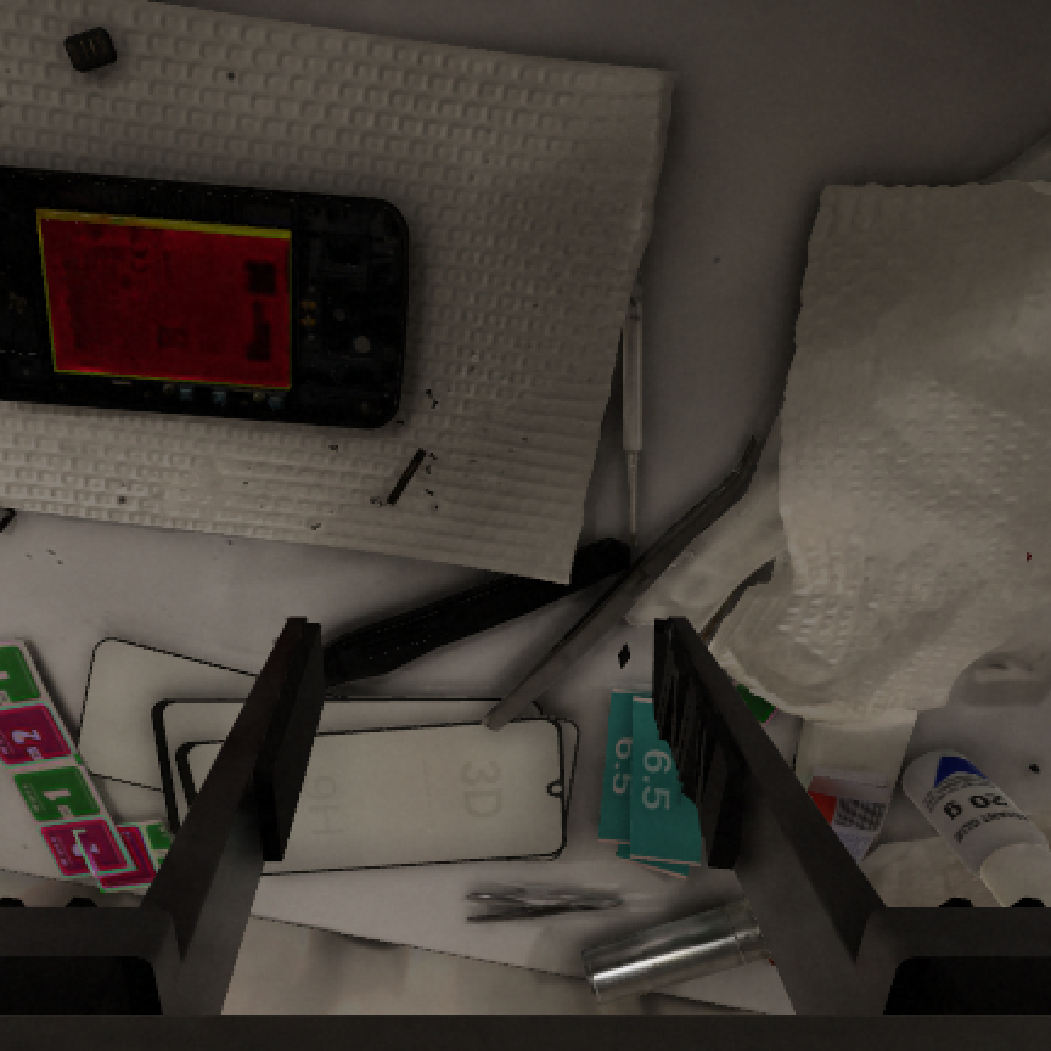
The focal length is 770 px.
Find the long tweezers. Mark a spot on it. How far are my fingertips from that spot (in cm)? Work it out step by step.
Where the fingertips would meet: pixel (487, 660), depth ≈ 16.6 cm
Long tweezers: pixel (643, 565), depth ≈ 27.5 cm
Ahead = object depth - fingertip depth = 27.5 - 16.6 = 10.9 cm
Right of the fingertips ≈ 6.1 cm
Down from the fingertips ≈ -1.5 cm
Distance = sqrt(ahead^2 + right^2 + down^2) = sqrt(10.9^2 + 6.1^2 + (-1.5)^2) = 12.6 cm
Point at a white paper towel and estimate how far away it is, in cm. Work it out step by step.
Pixel: (1018, 407)
Edges: (903, 707), (1033, 182)
Size in the image = sqrt((1033 - 903)^2 + (707 - 182)^2) = 541 px
True size ≈ 18.9 cm
Depth = focal length * true size / size in the image = 770 * 18.9 / 541 = 26.9 cm
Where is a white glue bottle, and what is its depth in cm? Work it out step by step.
Pixel: (935, 791)
Edges: (914, 760), (1002, 847)
Size in the image = sqrt((1002 - 914)^2 + (847 - 760)^2) = 124 px
True size ≈ 4.6 cm
Depth = focal length * true size / size in the image = 770 * 4.6 / 124 = 28.6 cm
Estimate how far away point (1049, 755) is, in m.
0.319
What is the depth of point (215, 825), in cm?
10.7
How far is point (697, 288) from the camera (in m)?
0.250
